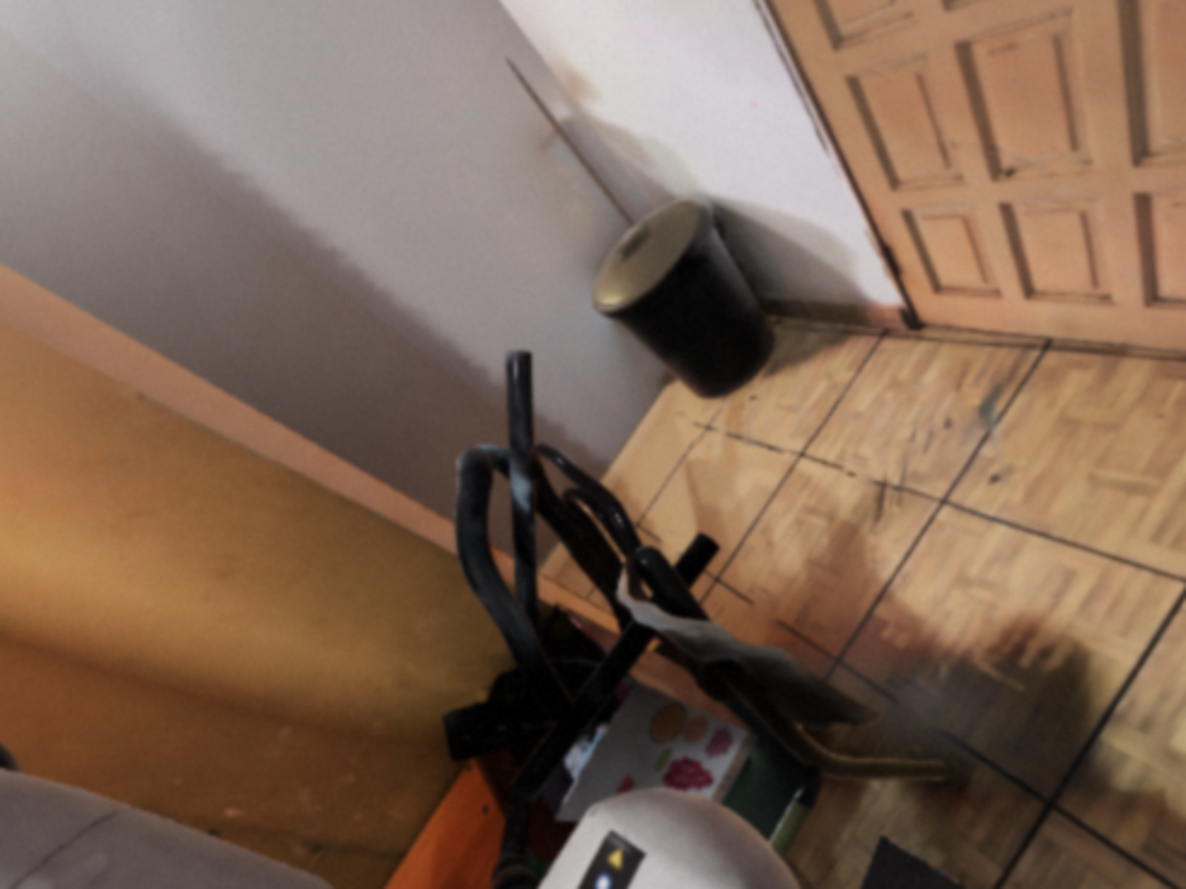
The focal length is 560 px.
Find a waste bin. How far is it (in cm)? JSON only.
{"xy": [646, 291], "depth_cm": 165.2}
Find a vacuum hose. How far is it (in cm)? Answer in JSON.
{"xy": [469, 535], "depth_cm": 62.0}
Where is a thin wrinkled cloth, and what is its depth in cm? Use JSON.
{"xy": [771, 663], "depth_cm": 60.1}
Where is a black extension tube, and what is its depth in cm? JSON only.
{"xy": [631, 638], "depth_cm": 63.7}
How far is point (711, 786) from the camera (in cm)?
77.7
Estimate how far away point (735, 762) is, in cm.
79.7
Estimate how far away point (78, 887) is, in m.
0.15
